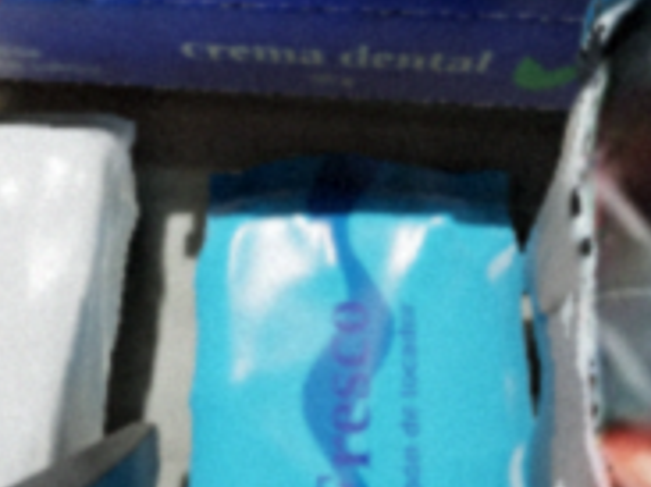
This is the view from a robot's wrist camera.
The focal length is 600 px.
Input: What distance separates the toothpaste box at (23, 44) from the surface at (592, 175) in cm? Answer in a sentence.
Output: The estimated distance from the surface at (592, 175) to the toothpaste box at (23, 44) is 11.0 centimetres.
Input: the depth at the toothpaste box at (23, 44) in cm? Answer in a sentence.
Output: From the lens, the toothpaste box at (23, 44) is about 12.0 centimetres away.
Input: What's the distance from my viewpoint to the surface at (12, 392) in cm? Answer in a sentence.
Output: Relative to the camera, the surface at (12, 392) sits at a depth of 9.4 centimetres.
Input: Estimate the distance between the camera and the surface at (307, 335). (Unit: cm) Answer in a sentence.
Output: Looking through the camera, the surface at (307, 335) is about 10.4 centimetres away.
